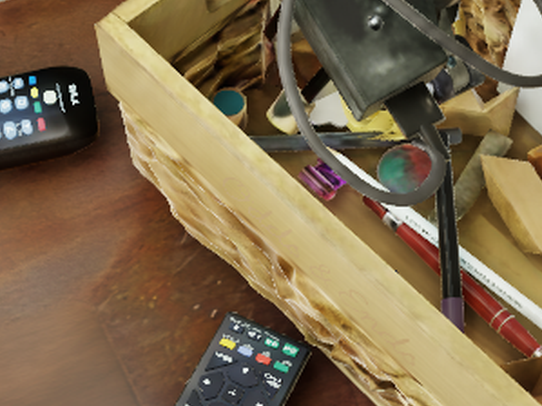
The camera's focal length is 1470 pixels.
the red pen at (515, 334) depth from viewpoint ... 27 inches.
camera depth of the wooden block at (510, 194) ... 29 inches.
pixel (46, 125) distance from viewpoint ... 30 inches.
